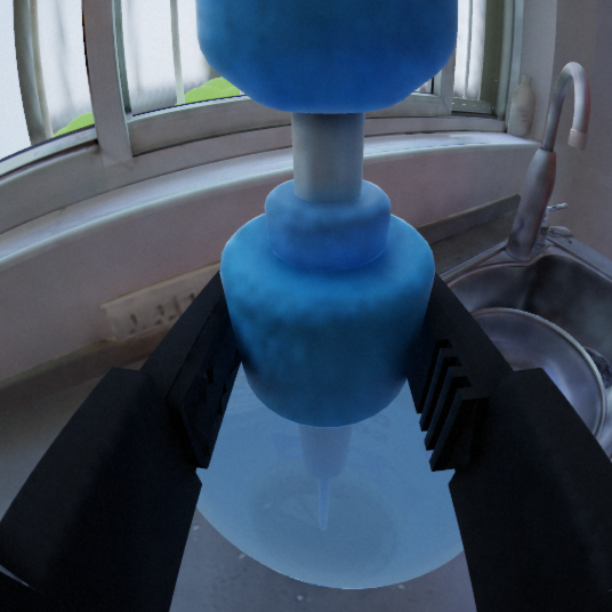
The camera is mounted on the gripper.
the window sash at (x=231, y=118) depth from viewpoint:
39 centimetres
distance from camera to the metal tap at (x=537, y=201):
45 centimetres
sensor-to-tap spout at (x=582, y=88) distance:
23 centimetres
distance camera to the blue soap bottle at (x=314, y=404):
5 centimetres
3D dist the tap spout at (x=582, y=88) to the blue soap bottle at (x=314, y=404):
47 centimetres
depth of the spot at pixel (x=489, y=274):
52 centimetres
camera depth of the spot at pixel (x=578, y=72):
23 centimetres
